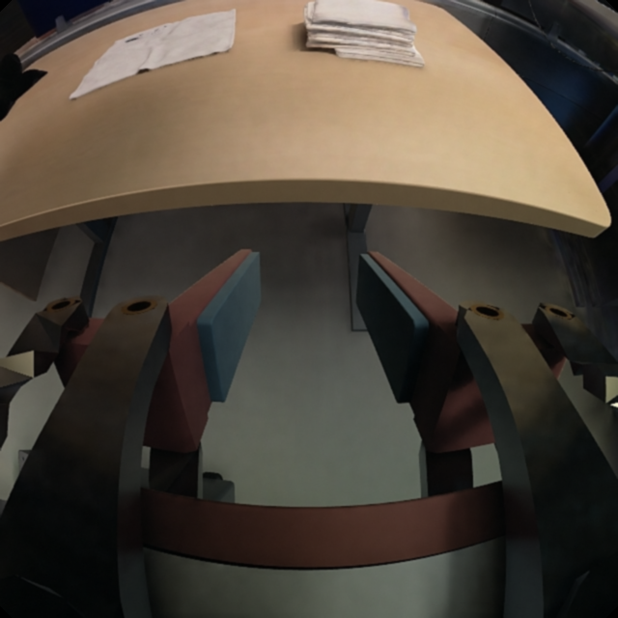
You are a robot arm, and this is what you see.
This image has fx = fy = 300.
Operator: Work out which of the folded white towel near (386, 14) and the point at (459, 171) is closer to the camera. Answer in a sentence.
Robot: I'd say the point at (459, 171).
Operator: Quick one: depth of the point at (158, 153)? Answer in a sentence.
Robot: It's 23.3 cm away.
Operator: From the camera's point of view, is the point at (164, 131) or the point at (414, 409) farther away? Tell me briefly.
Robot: Farther: the point at (164, 131)
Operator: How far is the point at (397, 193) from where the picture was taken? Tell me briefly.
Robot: Around 23.5 cm.
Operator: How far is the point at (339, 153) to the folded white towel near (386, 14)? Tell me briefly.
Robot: 33.1 cm
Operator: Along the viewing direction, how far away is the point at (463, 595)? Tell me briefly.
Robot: Roughly 1.0 cm.
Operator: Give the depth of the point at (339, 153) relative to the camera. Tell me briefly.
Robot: Depth: 23.3 cm.
